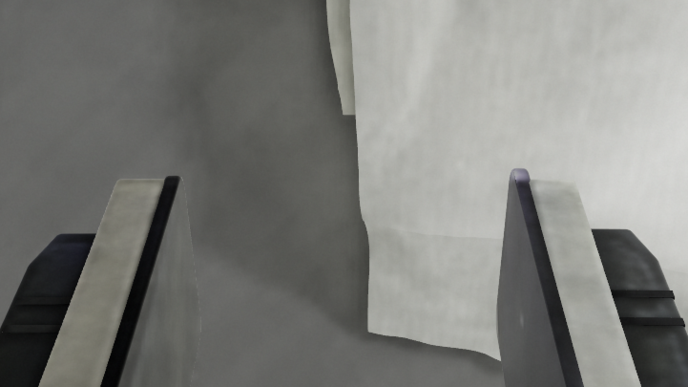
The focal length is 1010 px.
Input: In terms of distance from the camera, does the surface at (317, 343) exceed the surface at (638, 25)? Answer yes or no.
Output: Yes.
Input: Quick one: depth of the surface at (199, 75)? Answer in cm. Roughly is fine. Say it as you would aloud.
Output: Twenty centimetres.
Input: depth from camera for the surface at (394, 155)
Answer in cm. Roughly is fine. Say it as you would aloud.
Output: Sixteen centimetres.
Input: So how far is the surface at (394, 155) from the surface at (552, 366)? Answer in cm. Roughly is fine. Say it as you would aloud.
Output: Eight centimetres.
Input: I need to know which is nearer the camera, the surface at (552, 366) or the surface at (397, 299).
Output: The surface at (552, 366).
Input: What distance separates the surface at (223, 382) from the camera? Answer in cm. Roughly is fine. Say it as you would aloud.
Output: Twenty-four centimetres.
